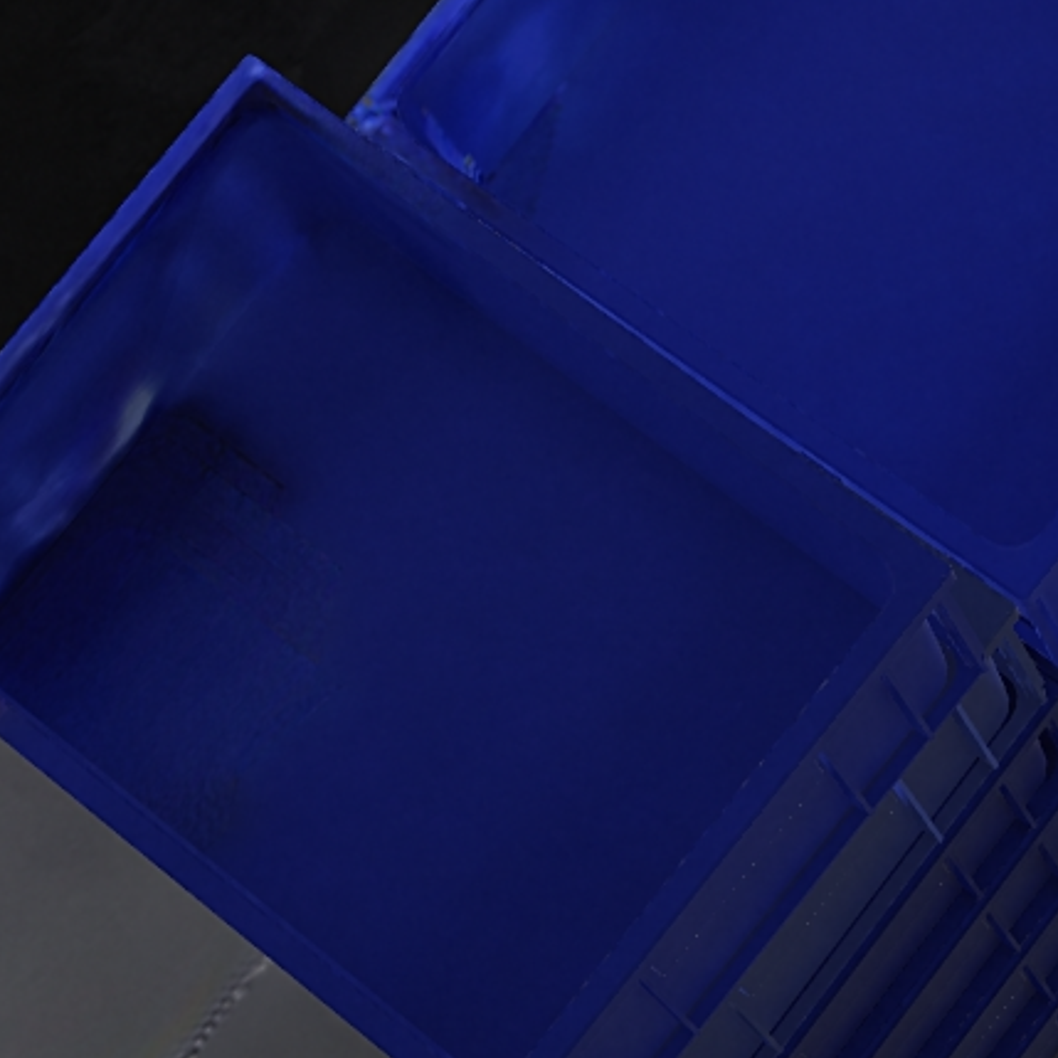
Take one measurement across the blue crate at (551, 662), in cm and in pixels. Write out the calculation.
Physical size ≈ 49.0 cm
Edges: (44, 300), (793, 913)
Apparent size = sqrt((793 - 44)^2 + (913 - 300)^2) = 968 px
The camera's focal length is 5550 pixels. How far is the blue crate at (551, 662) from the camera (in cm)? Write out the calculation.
Depth = focal length * physical size / apparent size = 5550 * 49.0 / 968 = 280.9 cm
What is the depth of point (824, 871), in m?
2.79
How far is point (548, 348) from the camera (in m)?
2.88
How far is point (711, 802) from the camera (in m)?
2.81
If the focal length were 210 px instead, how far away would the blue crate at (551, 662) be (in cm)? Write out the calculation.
Depth = focal length * physical size / apparent size = 210 * 49.0 / 968 = 10.6 cm
